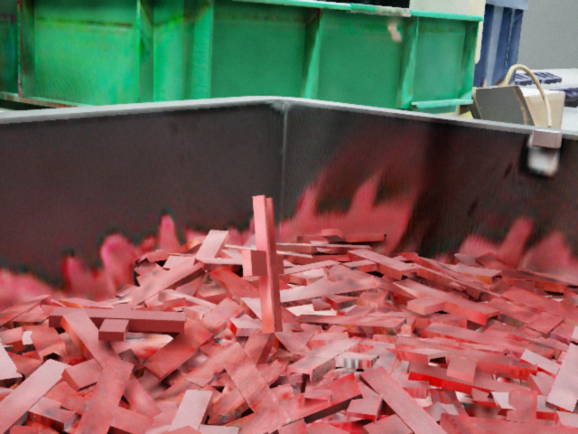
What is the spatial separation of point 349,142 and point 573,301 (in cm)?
13.4

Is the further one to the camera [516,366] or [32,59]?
[32,59]

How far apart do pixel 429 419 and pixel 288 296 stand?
0.09m

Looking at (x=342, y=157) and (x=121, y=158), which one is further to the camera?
(x=342, y=157)

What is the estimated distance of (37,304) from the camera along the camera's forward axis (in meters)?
0.30

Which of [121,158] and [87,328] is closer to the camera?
[87,328]

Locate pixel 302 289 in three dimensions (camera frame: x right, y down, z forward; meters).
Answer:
(0.005, 0.026, 0.319)

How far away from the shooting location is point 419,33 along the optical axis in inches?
25.96

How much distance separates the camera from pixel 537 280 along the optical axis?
33.7 cm

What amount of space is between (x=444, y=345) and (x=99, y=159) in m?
0.15

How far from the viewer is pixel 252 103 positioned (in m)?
0.40

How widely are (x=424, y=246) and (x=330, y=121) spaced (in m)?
0.07

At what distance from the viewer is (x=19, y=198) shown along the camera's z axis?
300mm

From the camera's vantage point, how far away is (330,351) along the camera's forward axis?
268 millimetres

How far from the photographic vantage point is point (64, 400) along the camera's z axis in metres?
0.24

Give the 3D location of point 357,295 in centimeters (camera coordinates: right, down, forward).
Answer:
(2.4, 2.8, 31.5)

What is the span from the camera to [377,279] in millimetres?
324
